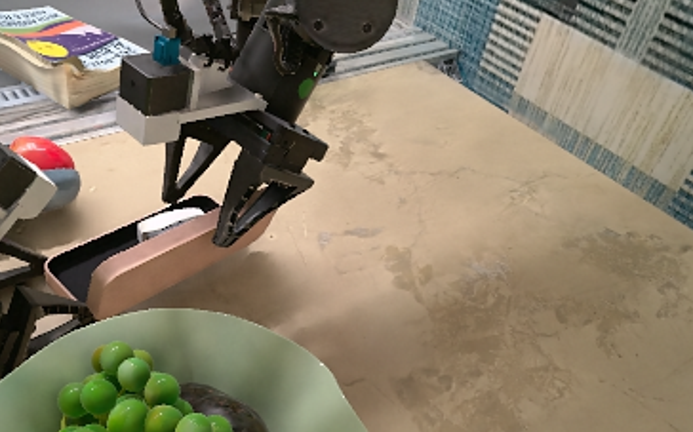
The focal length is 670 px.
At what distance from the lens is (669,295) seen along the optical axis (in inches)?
24.90

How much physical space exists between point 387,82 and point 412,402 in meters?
0.51

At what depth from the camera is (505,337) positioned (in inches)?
21.77

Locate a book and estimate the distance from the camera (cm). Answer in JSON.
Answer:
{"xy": [71, 78], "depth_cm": 69.9}

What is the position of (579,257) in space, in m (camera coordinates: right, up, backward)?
(0.222, -0.041, -0.655)

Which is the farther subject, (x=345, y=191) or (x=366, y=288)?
(x=345, y=191)

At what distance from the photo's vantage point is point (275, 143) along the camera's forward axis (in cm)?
43.0

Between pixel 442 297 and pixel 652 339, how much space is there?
0.18 metres

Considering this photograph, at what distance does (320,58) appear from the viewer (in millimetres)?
454

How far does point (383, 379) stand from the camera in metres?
0.50

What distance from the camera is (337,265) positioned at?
588 millimetres

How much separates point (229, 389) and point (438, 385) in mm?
164

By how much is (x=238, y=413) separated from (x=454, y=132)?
0.52 metres

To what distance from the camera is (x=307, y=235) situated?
0.61 metres

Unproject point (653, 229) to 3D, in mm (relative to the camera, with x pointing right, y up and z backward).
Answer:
(318, -14, -716)

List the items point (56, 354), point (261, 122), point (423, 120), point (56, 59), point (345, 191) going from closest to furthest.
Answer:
point (56, 354) → point (261, 122) → point (345, 191) → point (56, 59) → point (423, 120)

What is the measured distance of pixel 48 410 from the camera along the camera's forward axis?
1.244 ft

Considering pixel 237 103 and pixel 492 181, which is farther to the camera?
pixel 492 181
